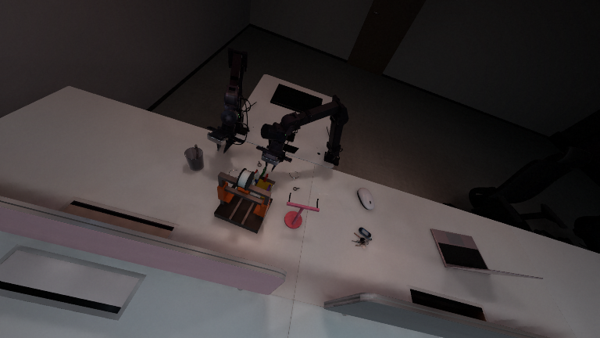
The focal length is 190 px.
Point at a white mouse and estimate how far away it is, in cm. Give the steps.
Position in the image: (368, 205)
Edges: (360, 187), (371, 209)
Apparent size = √((371 - 360)² + (209 - 187)²) = 25 px
Physical size ≈ 13.1 cm
Distance = focal length × physical size / apparent size = 190 × 13.1 / 25 = 99.6 cm
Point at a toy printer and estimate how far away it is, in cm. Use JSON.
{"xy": [245, 210], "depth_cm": 83.2}
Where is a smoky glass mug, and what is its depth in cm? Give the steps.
Position in the image: (197, 165)
Edges: (191, 147), (199, 170)
Apparent size = √((199 - 191)² + (170 - 147)²) = 24 px
Physical size ≈ 11.5 cm
Distance = focal length × physical size / apparent size = 190 × 11.5 / 24 = 91.0 cm
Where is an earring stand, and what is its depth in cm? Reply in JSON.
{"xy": [292, 221], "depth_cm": 86.5}
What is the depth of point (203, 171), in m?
0.930
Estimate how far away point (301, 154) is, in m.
1.190
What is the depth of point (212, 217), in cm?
80.8
